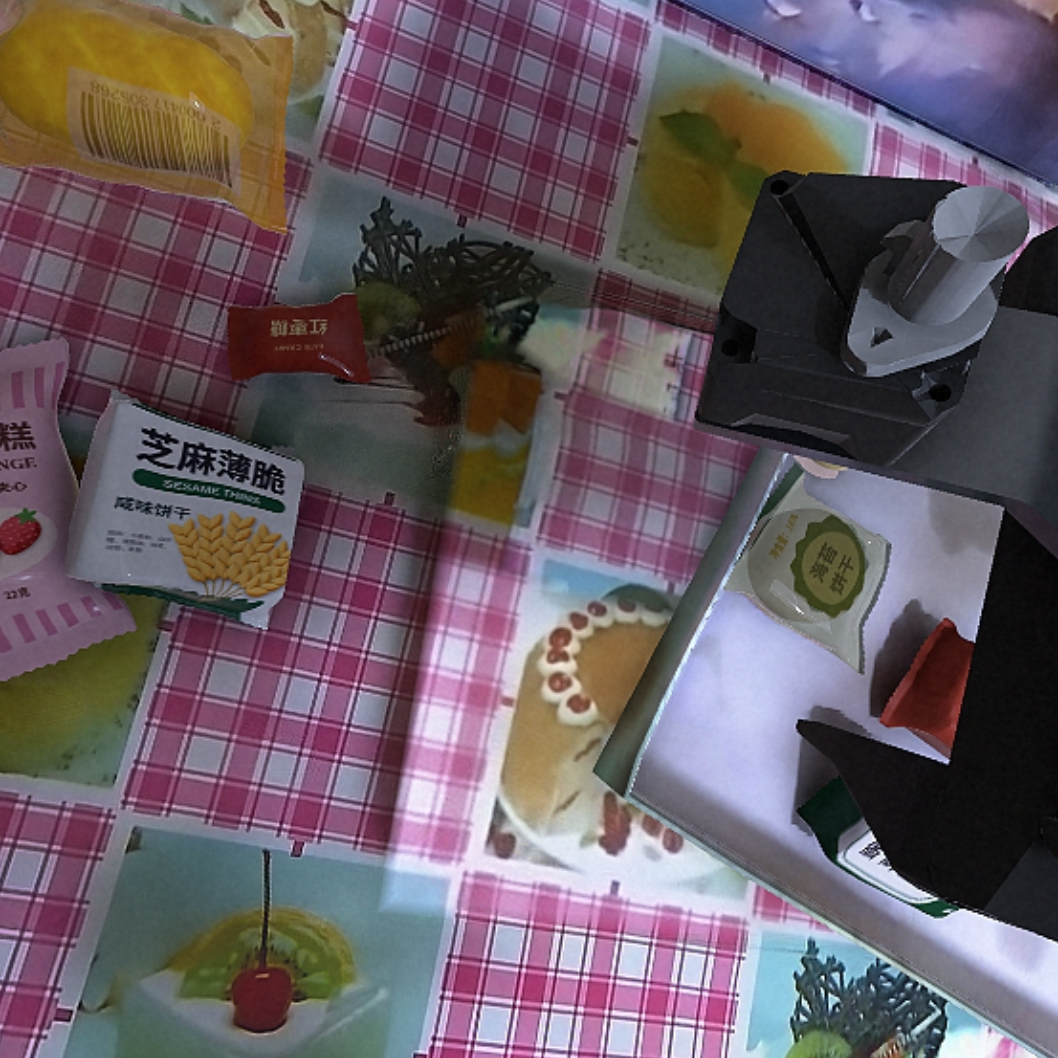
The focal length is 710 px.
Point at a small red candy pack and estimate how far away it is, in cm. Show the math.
Pixel: (308, 341)
Edges: (227, 346), (363, 337)
Size in pixels = √((363 - 227)² + (346 - 337)²) = 136 px
True size ≈ 5.1 cm
Distance = focal length · true size / size in pixels = 710 · 5.1 / 136 = 26.6 cm
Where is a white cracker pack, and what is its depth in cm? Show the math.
Pixel: (190, 538)
Edges: (166, 600), (209, 428)
Size in pixels = √((209 - 166)² + (600 - 428)²) = 177 px
True size ≈ 6.0 cm
Distance = focal length · true size / size in pixels = 710 · 6.0 / 177 = 24.1 cm
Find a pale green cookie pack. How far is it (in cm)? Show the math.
Pixel: (781, 567)
Edges: (789, 629), (855, 522)
Size in pixels = √((855 - 789)² + (629 - 522)²) = 126 px
True size ≈ 5.4 cm
Distance = focal length · true size / size in pixels = 710 · 5.4 / 126 = 30.4 cm
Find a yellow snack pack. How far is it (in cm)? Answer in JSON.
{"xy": [90, 98], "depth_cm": 22.6}
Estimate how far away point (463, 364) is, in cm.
29.4
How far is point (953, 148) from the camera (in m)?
0.37
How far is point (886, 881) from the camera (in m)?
0.29
